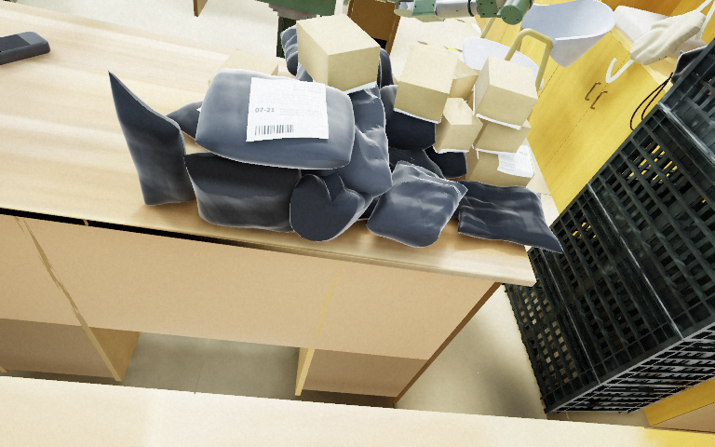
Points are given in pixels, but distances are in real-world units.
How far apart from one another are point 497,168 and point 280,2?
93.3 centimetres

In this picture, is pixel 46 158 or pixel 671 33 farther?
pixel 671 33

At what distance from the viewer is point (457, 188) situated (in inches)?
27.84

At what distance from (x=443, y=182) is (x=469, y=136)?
165 mm

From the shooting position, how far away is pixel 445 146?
2.592 feet

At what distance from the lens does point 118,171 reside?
2.222 feet

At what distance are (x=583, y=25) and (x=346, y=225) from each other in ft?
6.072

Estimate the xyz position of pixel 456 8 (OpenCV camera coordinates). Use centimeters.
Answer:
(29.5, -63.8, 120.6)

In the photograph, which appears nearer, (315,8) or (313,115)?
(313,115)

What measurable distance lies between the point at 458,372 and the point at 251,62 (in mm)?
1137

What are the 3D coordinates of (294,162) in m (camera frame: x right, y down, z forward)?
(-0.079, -0.077, 0.511)

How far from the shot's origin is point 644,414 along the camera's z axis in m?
1.389

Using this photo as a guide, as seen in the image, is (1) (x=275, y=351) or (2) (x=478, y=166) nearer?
(2) (x=478, y=166)

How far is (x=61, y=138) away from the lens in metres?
0.698

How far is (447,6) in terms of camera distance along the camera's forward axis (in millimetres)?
1223

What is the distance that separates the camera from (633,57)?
5.351 ft

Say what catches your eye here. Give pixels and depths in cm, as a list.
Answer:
- black parcel (458, 159): 81.2 cm
- black crate (625, 324): 107.1 cm
- brown box (498, 97): 72.7 cm
- mailer (276, 110): 52.9 cm

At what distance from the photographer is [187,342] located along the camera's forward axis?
1246 mm
